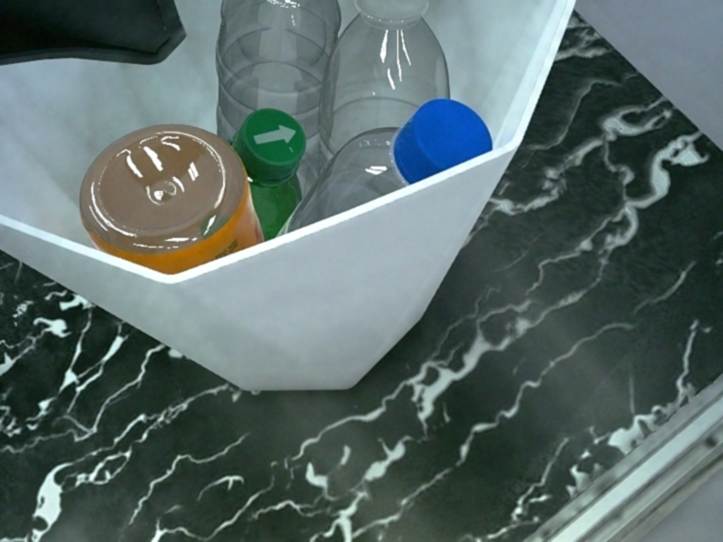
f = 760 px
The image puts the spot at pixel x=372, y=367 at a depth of 45.5 centimeters.
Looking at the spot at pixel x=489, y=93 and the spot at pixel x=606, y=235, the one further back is the spot at pixel x=606, y=235.
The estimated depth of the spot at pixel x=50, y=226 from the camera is 30.2 centimeters.
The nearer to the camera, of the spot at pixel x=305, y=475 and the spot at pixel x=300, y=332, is the spot at pixel x=300, y=332.
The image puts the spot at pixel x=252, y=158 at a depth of 32.5 centimeters.
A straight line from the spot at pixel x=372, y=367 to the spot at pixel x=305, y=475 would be 7.4 centimeters long.
